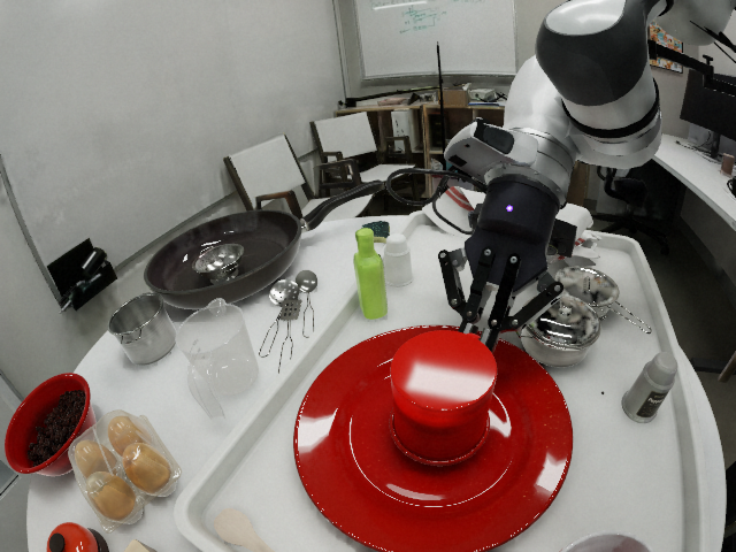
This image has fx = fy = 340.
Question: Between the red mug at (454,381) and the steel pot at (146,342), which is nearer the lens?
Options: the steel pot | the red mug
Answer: the red mug

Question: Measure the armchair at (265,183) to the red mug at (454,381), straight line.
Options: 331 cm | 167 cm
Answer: 167 cm

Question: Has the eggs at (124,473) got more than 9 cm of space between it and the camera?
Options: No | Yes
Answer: Yes

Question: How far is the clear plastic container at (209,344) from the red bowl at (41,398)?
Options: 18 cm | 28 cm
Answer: 28 cm

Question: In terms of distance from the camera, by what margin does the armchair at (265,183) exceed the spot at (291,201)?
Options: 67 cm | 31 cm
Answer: 31 cm

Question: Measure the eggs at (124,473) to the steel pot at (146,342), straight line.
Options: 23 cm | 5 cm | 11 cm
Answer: 23 cm

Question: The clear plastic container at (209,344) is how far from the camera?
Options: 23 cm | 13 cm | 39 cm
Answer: 39 cm

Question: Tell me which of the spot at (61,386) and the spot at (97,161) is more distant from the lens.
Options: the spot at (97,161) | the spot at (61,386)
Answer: the spot at (97,161)

